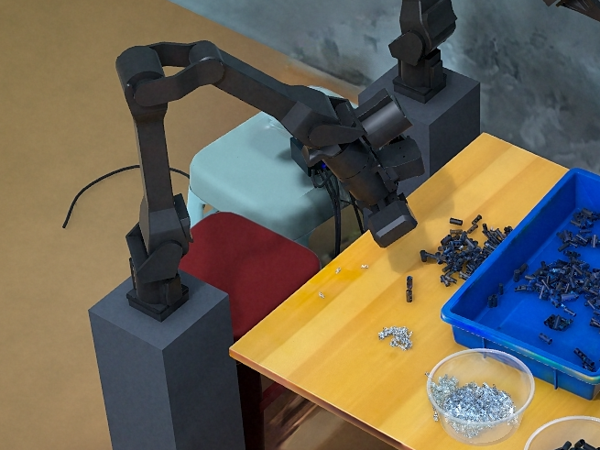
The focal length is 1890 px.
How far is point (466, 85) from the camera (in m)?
3.028
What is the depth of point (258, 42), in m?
3.989
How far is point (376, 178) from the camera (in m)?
2.599
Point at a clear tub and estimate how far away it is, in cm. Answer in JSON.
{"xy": [472, 361], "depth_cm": 248.7}
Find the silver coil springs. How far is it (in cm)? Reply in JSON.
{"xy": [469, 397], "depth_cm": 248.1}
